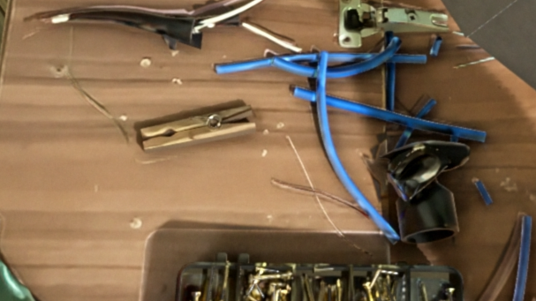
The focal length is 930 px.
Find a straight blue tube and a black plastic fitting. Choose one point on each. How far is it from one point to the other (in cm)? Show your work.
Straight blue tube: at (414, 121), depth ≈ 62.6 cm
Black plastic fitting: at (408, 177), depth ≈ 59.2 cm
Gap across the image ≈ 3.3 cm
Depth gap = 62.6 - 59.2 = 3.4 cm
Total distance = sqrt(gap across the image^2 + depth gap^2) = sqrt(3.3^2 + 3.4^2) = 4.7 cm
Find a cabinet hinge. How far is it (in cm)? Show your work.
Pixel: (397, 16)
Opposite edges: (338, 19), (447, 19)
Apparent size = 447 - 338 = 109 px
True size ≈ 8.0 cm
Depth = focal length * true size / apparent size = 930 * 8.0 / 109 = 68.3 cm
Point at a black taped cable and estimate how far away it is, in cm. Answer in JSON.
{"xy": [154, 25], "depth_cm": 61.9}
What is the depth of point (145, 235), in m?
0.573
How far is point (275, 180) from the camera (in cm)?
59.6
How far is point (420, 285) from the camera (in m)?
0.558
